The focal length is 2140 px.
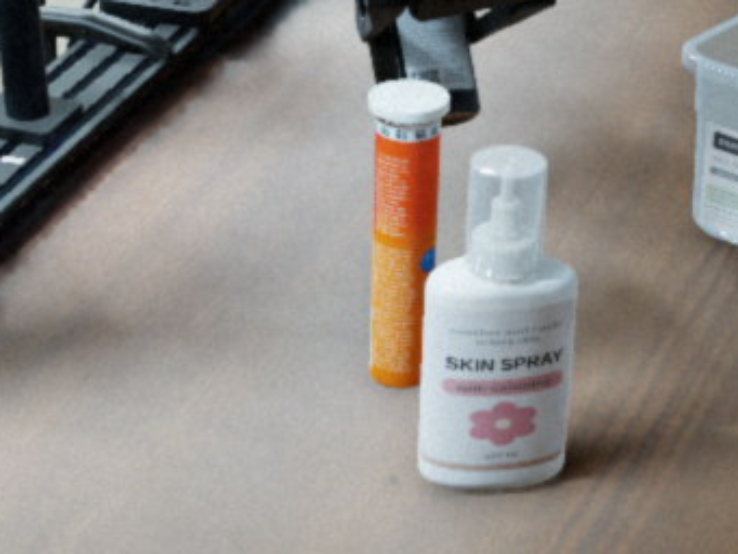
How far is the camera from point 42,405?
3.065ft

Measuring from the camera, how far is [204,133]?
1180 millimetres

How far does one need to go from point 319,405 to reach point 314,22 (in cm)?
43.7

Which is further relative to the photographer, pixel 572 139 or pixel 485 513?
pixel 572 139

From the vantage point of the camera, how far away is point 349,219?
3.587 feet

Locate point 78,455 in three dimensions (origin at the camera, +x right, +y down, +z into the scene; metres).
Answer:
(-0.123, 0.076, 0.901)

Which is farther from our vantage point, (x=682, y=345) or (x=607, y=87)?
(x=607, y=87)

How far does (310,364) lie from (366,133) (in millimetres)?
247

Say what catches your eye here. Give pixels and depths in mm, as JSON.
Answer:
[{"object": "white spray bottle", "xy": [498, 343], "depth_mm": 847}, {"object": "orange tube", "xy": [397, 172], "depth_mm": 900}]

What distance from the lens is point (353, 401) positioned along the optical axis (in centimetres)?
94.3

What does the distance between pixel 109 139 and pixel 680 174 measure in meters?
0.307

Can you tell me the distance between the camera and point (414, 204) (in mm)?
908

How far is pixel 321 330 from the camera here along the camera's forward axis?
0.996m

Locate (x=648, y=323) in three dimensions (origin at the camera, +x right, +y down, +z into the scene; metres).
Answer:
(0.131, 0.022, 1.008)

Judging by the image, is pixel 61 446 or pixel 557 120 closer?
pixel 61 446

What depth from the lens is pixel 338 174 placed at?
1.139 meters

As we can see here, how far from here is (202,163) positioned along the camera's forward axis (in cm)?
114.7
